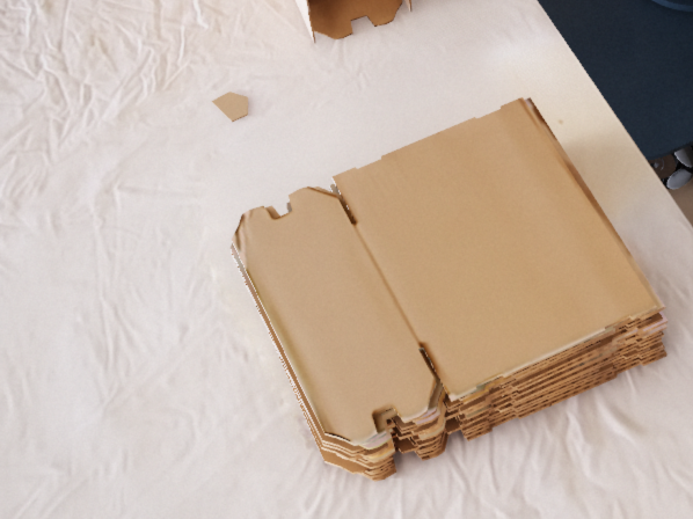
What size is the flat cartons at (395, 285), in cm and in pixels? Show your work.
Physical span ~ 28.5 cm
Endpoints: (279, 339), (586, 198)
Span in pixels = sqrt((586 - 279)**2 + (339 - 198)**2) = 338 px
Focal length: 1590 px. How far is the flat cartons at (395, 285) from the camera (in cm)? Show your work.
Depth = focal length * physical span / span in pixels = 1590 * 28.5 / 338 = 134.1 cm
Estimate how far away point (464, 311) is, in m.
1.30
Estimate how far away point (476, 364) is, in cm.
127.2
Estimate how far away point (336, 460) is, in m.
1.29
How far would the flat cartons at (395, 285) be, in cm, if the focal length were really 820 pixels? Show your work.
Depth = focal length * physical span / span in pixels = 820 * 28.5 / 338 = 69.1 cm
